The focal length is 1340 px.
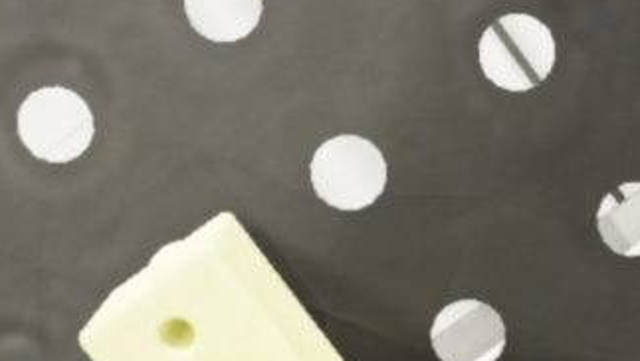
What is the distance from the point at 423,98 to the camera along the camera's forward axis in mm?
103

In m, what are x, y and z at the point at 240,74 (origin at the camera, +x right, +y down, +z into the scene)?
(-0.006, -0.008, 0.103)

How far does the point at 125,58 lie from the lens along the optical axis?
4.06 inches

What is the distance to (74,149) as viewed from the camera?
391mm

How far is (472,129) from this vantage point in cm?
10.3

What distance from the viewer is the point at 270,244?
0.345 feet

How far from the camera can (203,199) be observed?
0.105 metres

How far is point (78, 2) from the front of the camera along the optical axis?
4.04 inches

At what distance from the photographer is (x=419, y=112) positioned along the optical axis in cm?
10.3

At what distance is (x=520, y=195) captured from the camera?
4.08 inches
